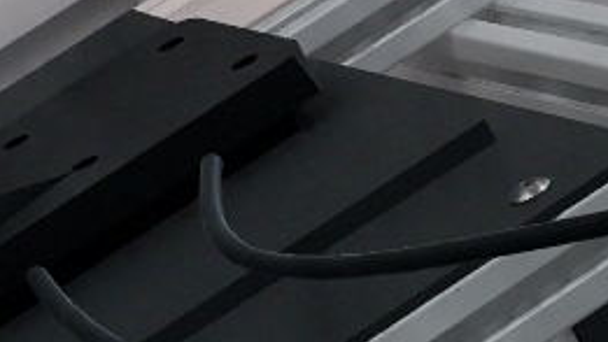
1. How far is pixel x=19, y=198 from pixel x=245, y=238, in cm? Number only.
5.4
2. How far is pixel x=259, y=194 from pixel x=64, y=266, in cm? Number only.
4.2
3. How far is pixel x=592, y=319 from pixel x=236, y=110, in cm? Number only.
38.7
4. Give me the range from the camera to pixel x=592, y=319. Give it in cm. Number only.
143.9
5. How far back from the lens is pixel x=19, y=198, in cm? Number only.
106.2
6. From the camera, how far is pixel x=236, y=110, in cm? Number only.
106.7
